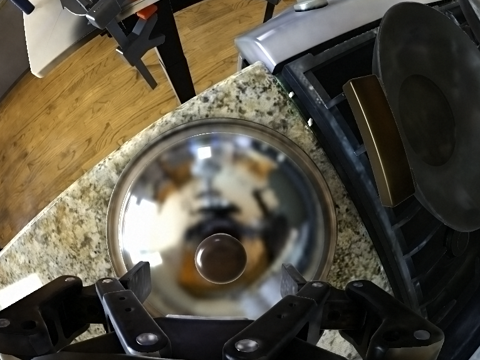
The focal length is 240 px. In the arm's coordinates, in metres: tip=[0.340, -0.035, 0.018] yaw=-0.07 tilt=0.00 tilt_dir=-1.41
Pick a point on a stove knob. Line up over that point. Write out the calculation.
Stove knob: at (301, 5)
Spot straight below the gripper: (217, 261)
Error right in the image ≈ 0.109 m
Error up in the image ≈ 0.302 m
Image right, in the arm's axes = (cos(yaw), sin(yaw)) = (cos(-0.07), sin(-0.07)) = (0.998, -0.070)
Image up, in the arm's axes = (-sin(yaw), cos(yaw)) = (0.070, 0.998)
Move = error right · image right + error up · image up = 0.109 · (0.998, -0.070) + 0.302 · (0.070, 0.998) = (0.130, 0.294) m
Goal = tip + move = (0.340, -0.035) + (0.130, 0.294) = (0.470, 0.259) m
Length of the move = √(0.130² + 0.294²) = 0.321 m
Lined up already (within 0.02 m)? 0.321 ≥ 0.02, so no
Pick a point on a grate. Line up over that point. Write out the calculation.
Grate: at (316, 104)
Spot straight below the gripper: (217, 261)
Error right in the image ≈ 0.102 m
Error up in the image ≈ 0.144 m
Image right, in the arm's axes = (cos(yaw), sin(yaw)) = (cos(-0.07), sin(-0.07)) = (0.998, -0.070)
Image up, in the arm's axes = (-sin(yaw), cos(yaw)) = (0.070, 0.998)
Move = error right · image right + error up · image up = 0.102 · (0.998, -0.070) + 0.144 · (0.070, 0.998) = (0.112, 0.137) m
Goal = tip + move = (0.340, -0.035) + (0.112, 0.137) = (0.452, 0.102) m
Length of the move = √(0.112² + 0.137²) = 0.177 m
Lined up already (within 0.02 m)? 0.177 ≥ 0.02, so no
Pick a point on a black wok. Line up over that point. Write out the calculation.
Black wok: at (425, 122)
Spot straight below the gripper: (217, 261)
Error right in the image ≈ 0.254 m
Error up in the image ≈ 0.134 m
Image right, in the arm's axes = (cos(yaw), sin(yaw)) = (cos(-0.07), sin(-0.07)) = (0.998, -0.070)
Image up, in the arm's axes = (-sin(yaw), cos(yaw)) = (0.070, 0.998)
Move = error right · image right + error up · image up = 0.254 · (0.998, -0.070) + 0.134 · (0.070, 0.998) = (0.263, 0.116) m
Goal = tip + move = (0.340, -0.035) + (0.263, 0.116) = (0.603, 0.081) m
Length of the move = √(0.263² + 0.116²) = 0.287 m
Lined up already (within 0.02 m)? 0.287 ≥ 0.02, so no
